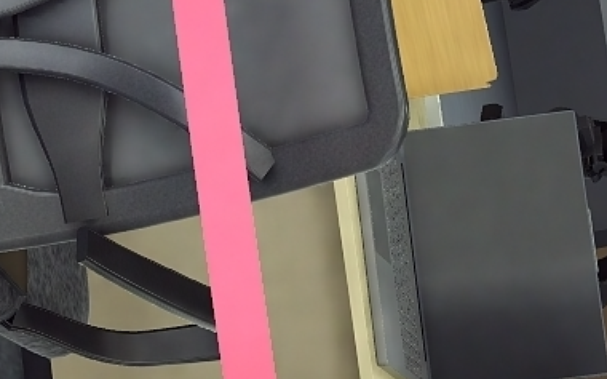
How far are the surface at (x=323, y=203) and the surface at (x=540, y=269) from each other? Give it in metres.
The distance is about 0.34 meters.
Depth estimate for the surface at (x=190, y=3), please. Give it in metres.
Its depth is about 2.72 meters.
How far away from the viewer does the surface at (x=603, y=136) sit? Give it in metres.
I'd say 4.13 meters.
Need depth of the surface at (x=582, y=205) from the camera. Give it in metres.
Somewhere near 3.88 meters.
